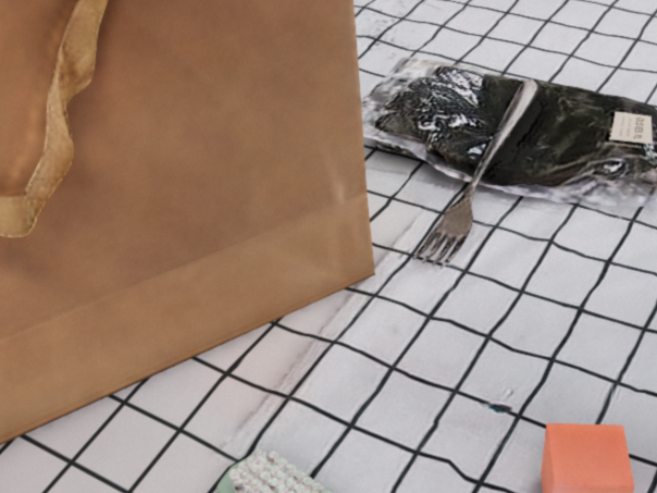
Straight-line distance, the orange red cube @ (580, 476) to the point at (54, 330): 274 mm.
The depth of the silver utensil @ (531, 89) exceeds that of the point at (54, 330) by 199 mm.
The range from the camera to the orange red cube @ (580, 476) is 506 mm.
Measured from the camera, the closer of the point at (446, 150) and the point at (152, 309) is the point at (152, 309).
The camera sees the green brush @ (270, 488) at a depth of 534 mm.
